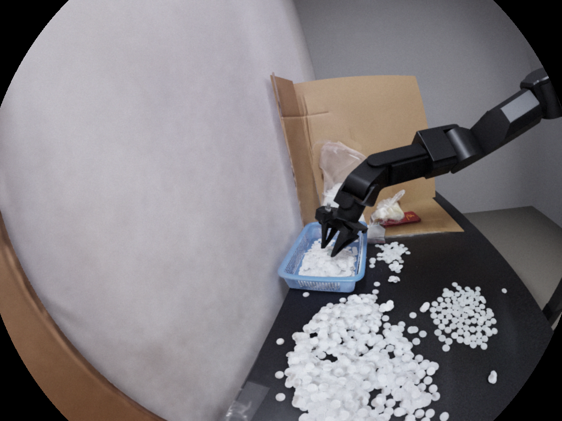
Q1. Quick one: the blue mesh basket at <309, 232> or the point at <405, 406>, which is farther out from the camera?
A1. I think the blue mesh basket at <309, 232>.

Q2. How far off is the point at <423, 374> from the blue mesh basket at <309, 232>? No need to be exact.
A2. Around 54 centimetres, point to point.

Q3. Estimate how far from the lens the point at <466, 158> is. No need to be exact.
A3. It's roughly 34 centimetres from the lens.

